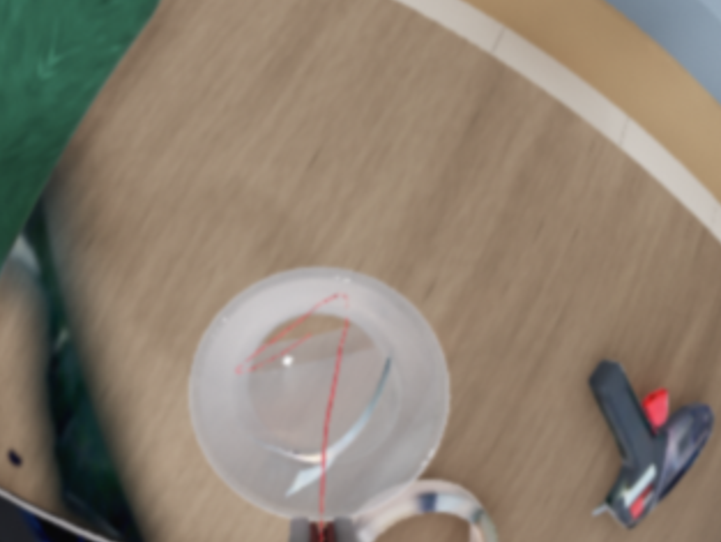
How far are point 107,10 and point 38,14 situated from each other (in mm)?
52

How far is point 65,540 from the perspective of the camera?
226 millimetres

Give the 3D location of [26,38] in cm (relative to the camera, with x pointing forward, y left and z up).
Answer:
(14.7, 14.9, 10.6)

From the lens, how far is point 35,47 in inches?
6.15

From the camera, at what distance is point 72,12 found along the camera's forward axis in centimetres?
16.6

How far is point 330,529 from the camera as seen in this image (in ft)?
0.375

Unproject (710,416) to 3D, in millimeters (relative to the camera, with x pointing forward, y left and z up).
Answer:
(279, -283, -117)

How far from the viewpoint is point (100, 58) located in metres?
0.211

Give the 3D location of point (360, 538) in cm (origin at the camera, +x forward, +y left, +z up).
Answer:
(23.9, -0.4, -15.8)

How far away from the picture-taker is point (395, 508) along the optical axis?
0.242 meters

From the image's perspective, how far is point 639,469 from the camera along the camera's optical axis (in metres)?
0.269

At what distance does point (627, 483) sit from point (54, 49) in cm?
44.9

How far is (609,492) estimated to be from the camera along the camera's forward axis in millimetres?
284

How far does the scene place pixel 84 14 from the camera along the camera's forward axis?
17.5 centimetres
